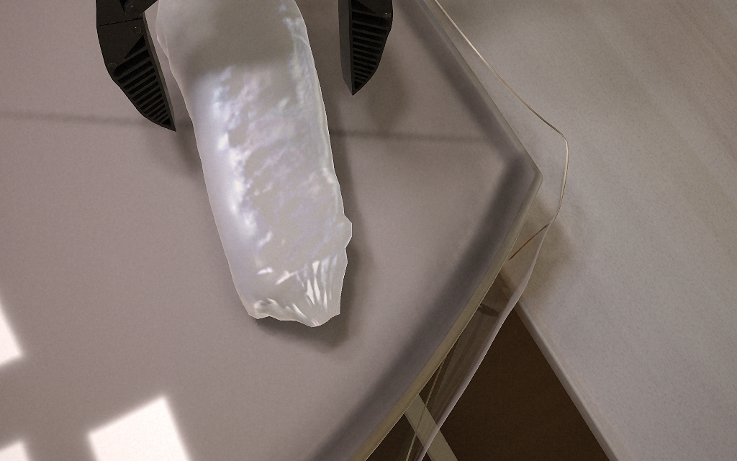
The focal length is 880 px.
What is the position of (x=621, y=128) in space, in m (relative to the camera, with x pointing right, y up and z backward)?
(0.184, 0.074, -0.639)

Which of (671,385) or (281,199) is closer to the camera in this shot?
(281,199)

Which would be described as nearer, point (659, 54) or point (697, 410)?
point (697, 410)

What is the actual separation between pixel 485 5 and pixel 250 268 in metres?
0.34

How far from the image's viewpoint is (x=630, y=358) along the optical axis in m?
0.57

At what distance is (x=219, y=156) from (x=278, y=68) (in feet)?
0.20

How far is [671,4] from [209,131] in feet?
1.34

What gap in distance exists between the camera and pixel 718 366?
0.57 m

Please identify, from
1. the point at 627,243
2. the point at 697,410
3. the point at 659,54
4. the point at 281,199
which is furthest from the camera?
the point at 659,54

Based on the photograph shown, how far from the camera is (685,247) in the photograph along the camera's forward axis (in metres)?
0.61

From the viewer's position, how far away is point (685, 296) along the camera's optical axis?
0.59m

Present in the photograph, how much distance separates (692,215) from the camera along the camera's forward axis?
0.62m

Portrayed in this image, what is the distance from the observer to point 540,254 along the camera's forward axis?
0.60 meters

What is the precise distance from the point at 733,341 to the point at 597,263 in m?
0.10

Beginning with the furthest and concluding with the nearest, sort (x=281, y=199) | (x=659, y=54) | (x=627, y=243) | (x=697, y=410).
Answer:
(x=659, y=54)
(x=627, y=243)
(x=697, y=410)
(x=281, y=199)

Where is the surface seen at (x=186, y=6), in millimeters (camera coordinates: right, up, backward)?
(-102, 125, -491)

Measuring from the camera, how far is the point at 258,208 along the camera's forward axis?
0.44m

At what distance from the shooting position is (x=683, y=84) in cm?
65.8

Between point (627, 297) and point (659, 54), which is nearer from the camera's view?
point (627, 297)

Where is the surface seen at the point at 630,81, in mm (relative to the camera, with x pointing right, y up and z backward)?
(195, 111, -655)

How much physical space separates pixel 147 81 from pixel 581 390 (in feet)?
1.07

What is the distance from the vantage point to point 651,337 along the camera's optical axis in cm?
57.9

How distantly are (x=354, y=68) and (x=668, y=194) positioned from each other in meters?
0.28
